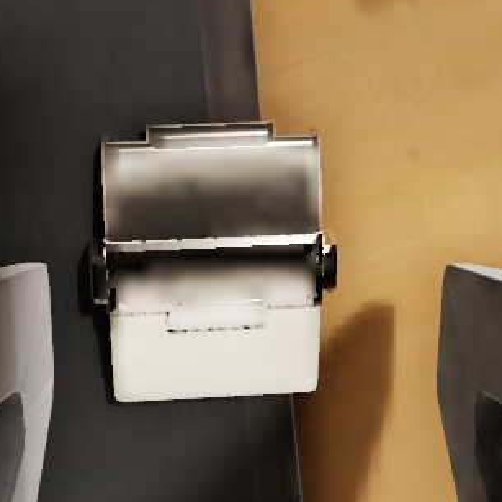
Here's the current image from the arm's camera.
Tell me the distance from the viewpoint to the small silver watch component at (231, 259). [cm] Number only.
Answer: 10.1
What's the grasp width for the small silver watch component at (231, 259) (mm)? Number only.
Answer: 25
